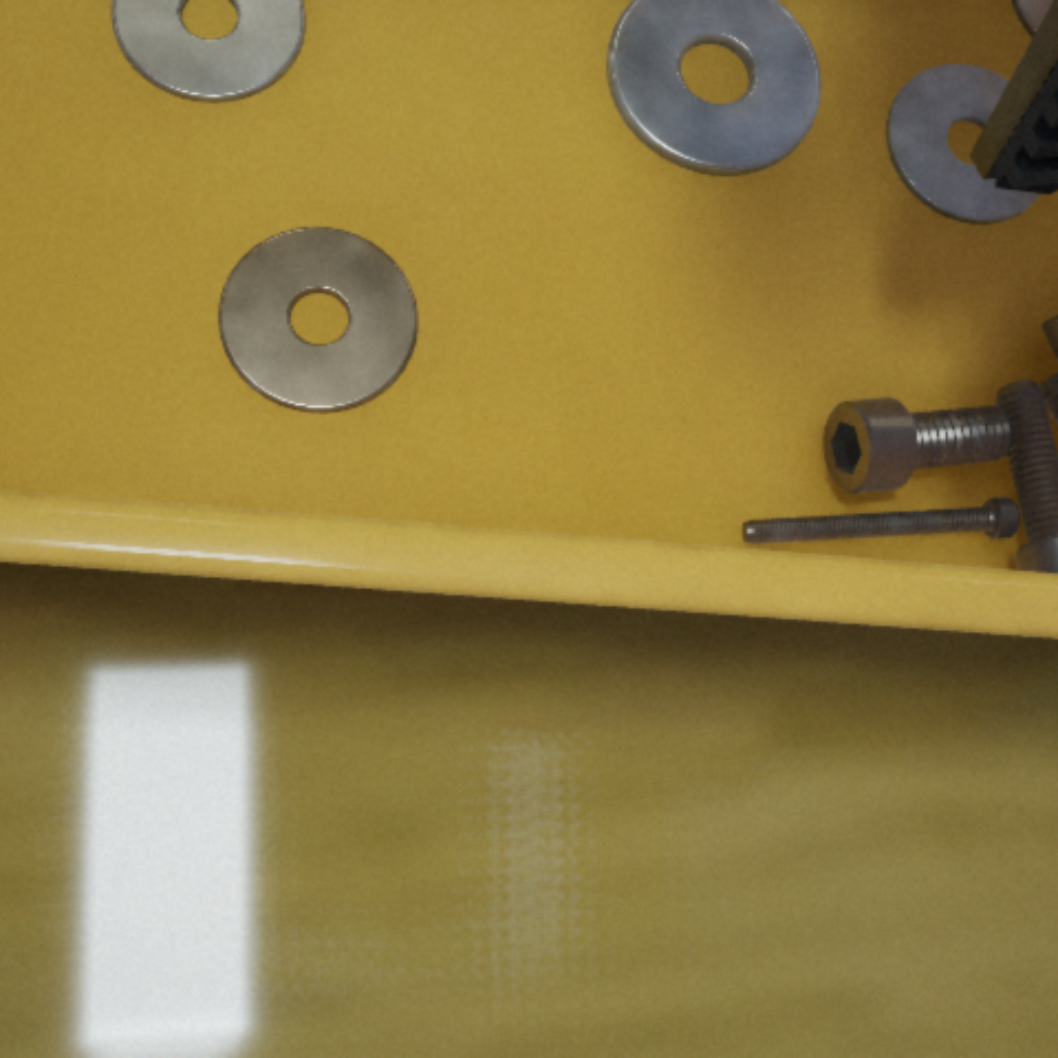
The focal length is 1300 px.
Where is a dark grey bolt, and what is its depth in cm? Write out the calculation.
Position in the image: (889, 446)
Edge pixels: (824, 450), (1013, 429)
Size in pixels = sqrt((1013 - 824)**2 + (450 - 429)**2) = 190 px
Actual size ~ 2.4 cm
Depth = focal length * actual size / size in pixels = 1300 * 2.4 / 190 = 16.4 cm
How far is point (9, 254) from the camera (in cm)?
15.9
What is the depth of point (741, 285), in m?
0.174
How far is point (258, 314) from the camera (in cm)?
16.1
